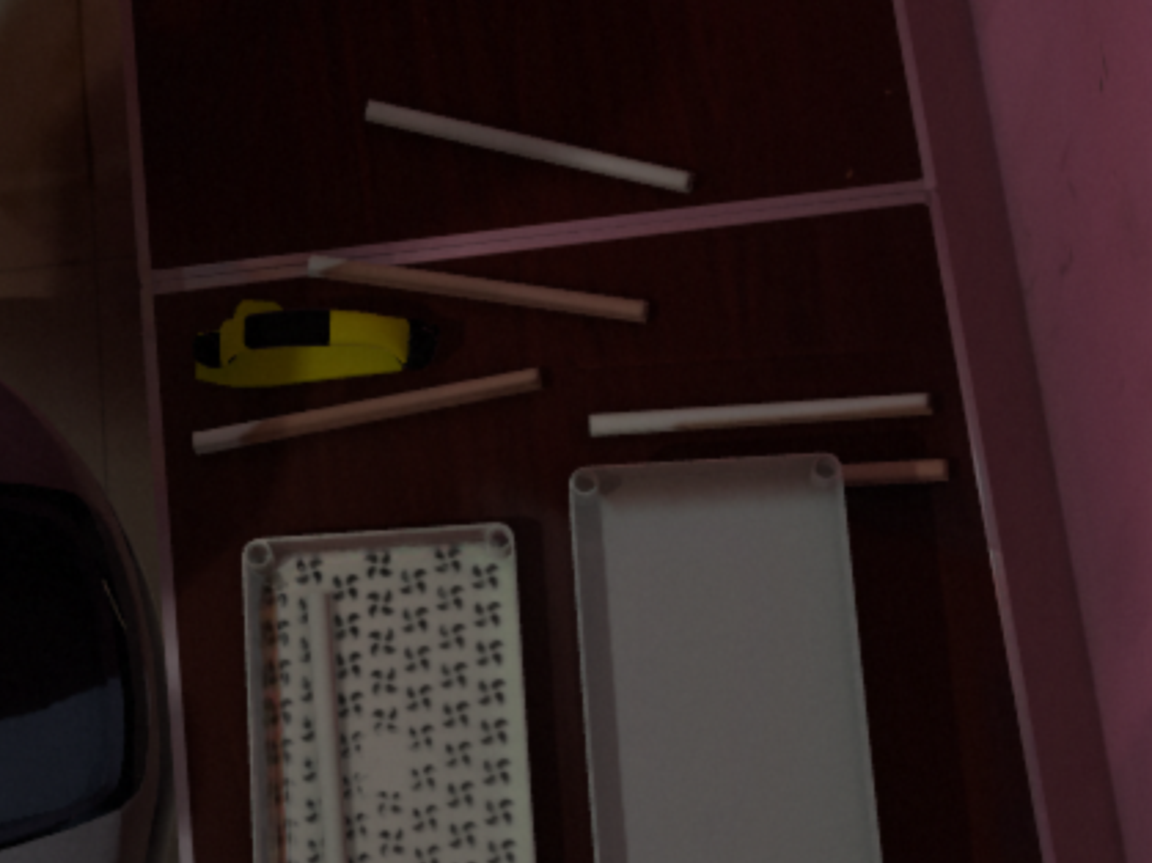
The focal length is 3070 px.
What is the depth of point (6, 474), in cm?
243.9
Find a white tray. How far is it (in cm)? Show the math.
Pixel: (663, 575)
Opposite edges: (585, 708), (862, 687)
Apparent size = sqrt((862 - 585)^2 + (708 - 687)^2) = 278 px
Physical size ≈ 18.3 cm
Distance = focal length * physical size / apparent size = 3070 * 18.3 / 278 = 202.1 cm
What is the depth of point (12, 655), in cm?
248.5
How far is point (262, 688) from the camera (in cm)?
207.1
